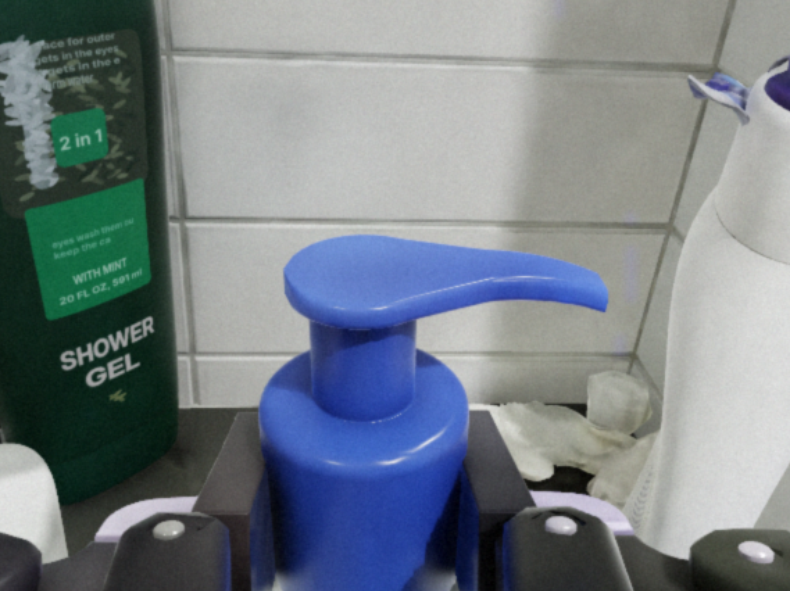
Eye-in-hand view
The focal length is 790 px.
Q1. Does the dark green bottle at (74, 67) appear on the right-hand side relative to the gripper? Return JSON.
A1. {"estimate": false}

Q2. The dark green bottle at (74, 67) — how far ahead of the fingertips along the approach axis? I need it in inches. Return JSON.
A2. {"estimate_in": 5.4}

